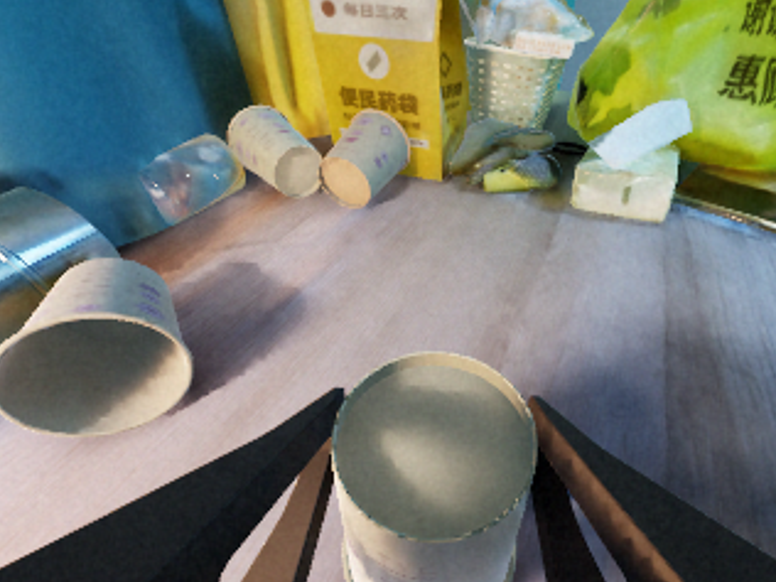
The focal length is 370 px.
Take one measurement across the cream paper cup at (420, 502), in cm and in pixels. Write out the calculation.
Real span ≈ 4.4 cm
Edges: (339, 502), (525, 502)
Apparent span = 525 − 339 = 186 px
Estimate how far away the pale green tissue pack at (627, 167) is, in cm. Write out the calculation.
Real span ≈ 10.3 cm
Edges: (614, 215), (645, 108)
Apparent span = √((645 − 614)² + (215 − 108)²) = 111 px
Distance = focal length × real span / apparent span = 370 × 10.3 / 111 = 34.3 cm
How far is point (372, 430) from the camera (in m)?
0.106
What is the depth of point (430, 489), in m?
0.094
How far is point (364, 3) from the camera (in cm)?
33.2
